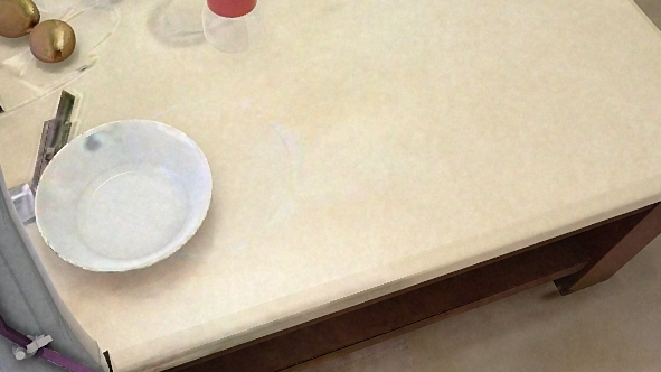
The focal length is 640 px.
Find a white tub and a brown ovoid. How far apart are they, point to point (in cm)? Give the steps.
White tub: pixel (109, 186), depth ≈ 69.6 cm
Brown ovoid: pixel (46, 35), depth ≈ 76.8 cm
Gap in the image plane ≈ 20.2 cm
Depth gap = 76.8 - 69.6 = 7.2 cm
Total distance = sqrt(gap in the image plane^2 + depth gap^2) = sqrt(20.2^2 + 7.2^2) = 21.4 cm
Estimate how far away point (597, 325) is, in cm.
110.6
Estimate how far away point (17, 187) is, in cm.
69.0
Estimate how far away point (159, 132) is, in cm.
69.4
